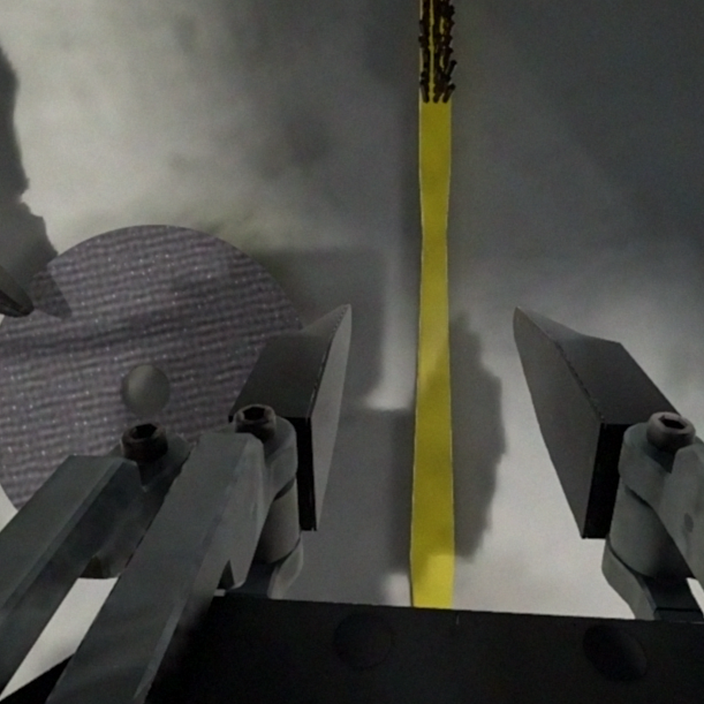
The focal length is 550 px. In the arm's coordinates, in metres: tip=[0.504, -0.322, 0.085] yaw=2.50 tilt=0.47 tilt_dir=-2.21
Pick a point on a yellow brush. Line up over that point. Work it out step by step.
Yellow brush: at (436, 57)
Spot straight below the gripper: (425, 323)
Error right in the image ≈ 0.002 m
Error up in the image ≈ 0.080 m
Image right, in the arm's axes = (cos(yaw), sin(yaw)) = (cos(2.50), sin(2.50)) = (-0.801, 0.598)
Image up, in the arm's axes = (-sin(yaw), cos(yaw)) = (-0.598, -0.801)
Move = error right × image right + error up × image up = 0.002 × (-0.801, 0.598) + 0.080 × (-0.598, -0.801) = (-0.049, -0.063) m
Goal = tip + move = (0.504, -0.322) + (-0.049, -0.063) = (0.455, -0.385) m
Distance to move = √((-0.049)² + (-0.063)²) = 0.080 m
Lined up to begin with (within 0.02 m)? 0.080 ≥ 0.02, so no
